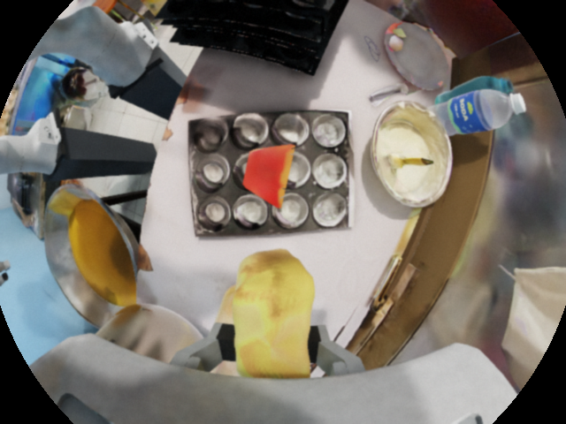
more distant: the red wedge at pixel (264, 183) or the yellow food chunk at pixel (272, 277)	the red wedge
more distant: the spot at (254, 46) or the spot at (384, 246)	the spot at (384, 246)
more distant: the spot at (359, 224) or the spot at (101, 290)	the spot at (101, 290)
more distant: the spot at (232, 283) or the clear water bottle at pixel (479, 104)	the spot at (232, 283)
